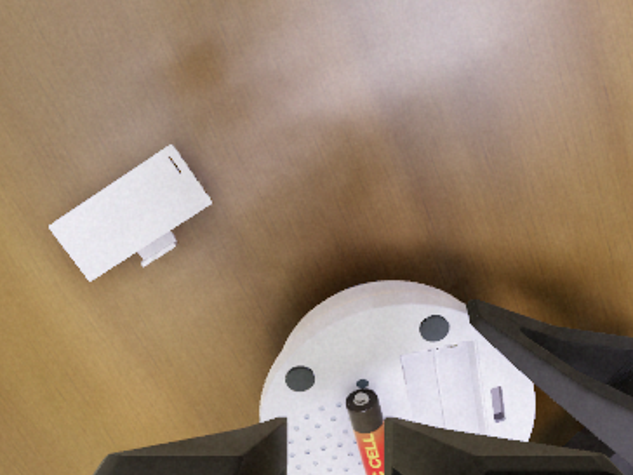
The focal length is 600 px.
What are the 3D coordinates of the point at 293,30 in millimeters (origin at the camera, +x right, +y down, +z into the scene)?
(-8, -66, 186)

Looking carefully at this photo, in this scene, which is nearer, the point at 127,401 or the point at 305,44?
the point at 305,44

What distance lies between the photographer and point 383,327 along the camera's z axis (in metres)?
0.182

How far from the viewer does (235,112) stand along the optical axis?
196mm

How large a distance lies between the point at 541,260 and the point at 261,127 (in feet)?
0.371

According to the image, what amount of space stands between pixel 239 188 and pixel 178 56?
48 mm

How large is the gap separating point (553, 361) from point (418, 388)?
5.1 cm

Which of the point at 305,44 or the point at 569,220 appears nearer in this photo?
the point at 305,44

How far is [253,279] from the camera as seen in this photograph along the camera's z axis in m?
0.221

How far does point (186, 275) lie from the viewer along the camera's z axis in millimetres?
219

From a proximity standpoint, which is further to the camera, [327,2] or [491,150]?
[491,150]

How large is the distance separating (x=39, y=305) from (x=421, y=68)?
0.524 ft

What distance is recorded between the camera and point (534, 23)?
0.619 feet

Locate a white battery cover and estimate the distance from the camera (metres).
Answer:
[119, 227], 0.207 metres

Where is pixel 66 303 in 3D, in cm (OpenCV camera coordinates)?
(-9.1, 2.3, 22.2)

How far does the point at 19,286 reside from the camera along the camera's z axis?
8.58 inches

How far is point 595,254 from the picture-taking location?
0.733 ft

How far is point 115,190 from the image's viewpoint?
20.3 centimetres
